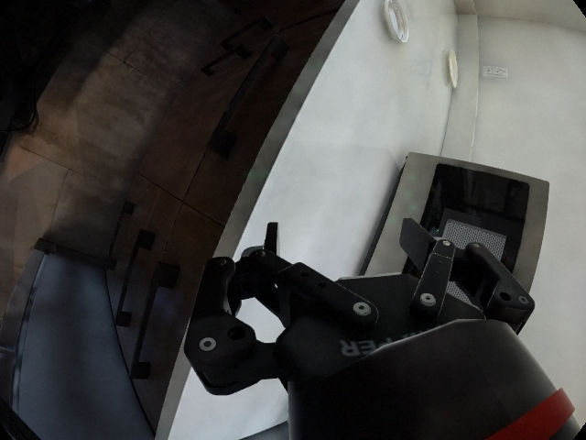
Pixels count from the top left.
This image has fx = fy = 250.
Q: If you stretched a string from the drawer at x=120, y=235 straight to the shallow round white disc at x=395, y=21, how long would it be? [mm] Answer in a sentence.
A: The estimated distance from the shallow round white disc at x=395, y=21 to the drawer at x=120, y=235 is 930 millimeters.
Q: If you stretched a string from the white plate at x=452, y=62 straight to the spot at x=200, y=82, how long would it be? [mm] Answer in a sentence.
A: The estimated distance from the spot at x=200, y=82 to the white plate at x=452, y=62 is 915 millimeters.
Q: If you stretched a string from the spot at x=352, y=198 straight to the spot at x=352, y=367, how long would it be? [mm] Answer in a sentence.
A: The estimated distance from the spot at x=352, y=367 to the spot at x=352, y=198 is 332 millimeters.
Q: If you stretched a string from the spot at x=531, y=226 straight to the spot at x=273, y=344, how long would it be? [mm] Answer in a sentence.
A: The estimated distance from the spot at x=273, y=344 to the spot at x=531, y=226 is 410 millimeters.
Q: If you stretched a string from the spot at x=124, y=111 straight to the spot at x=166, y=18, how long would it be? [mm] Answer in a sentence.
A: The estimated distance from the spot at x=166, y=18 to the spot at x=124, y=111 is 437 millimeters.
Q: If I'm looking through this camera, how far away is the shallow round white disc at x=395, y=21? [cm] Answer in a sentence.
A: Seen from the camera, the shallow round white disc at x=395, y=21 lies at a depth of 33.1 centimeters.
